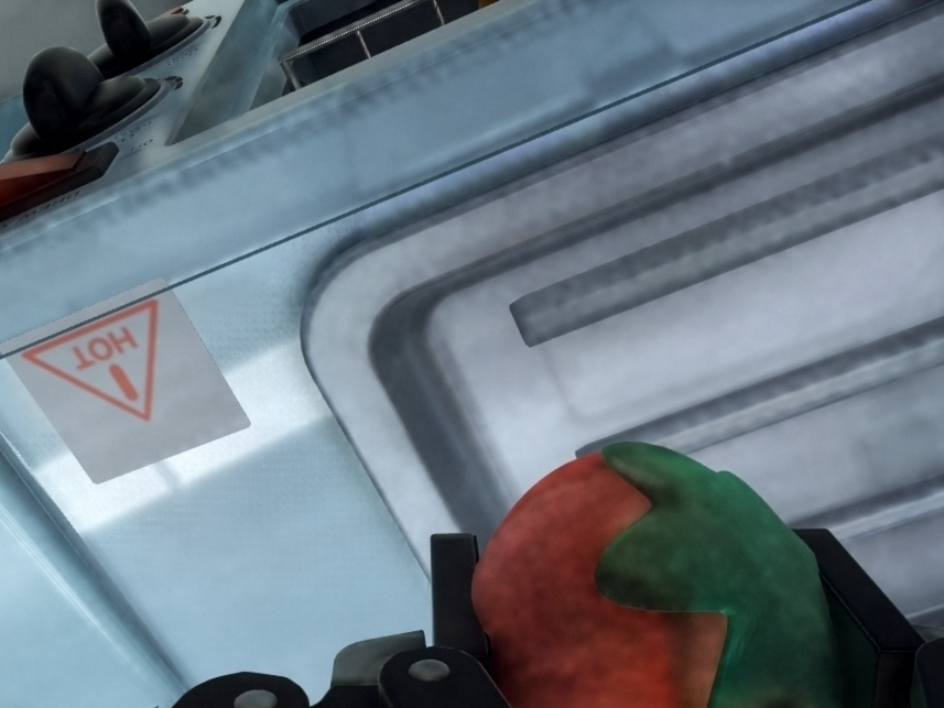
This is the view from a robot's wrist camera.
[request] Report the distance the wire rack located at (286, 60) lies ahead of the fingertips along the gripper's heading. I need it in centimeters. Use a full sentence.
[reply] The forward distance from the fingertips along the tool axis to the wire rack located at (286, 60) is 14.1 centimetres.
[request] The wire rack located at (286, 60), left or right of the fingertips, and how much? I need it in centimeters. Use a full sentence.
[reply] Laterally, the wire rack located at (286, 60) lies away from the gripper tips by 6.3 centimetres left.
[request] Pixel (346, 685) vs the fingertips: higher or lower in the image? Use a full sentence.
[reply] Pixel (346, 685) is lower in the image.
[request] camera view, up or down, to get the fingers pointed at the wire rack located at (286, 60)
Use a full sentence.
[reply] In the wrist camera frame, the gripper points at the wire rack located at (286, 60) by going up.
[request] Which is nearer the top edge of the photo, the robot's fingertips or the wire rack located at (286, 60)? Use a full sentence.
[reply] The wire rack located at (286, 60) is nearer the top of the photo than the robot's fingertips.
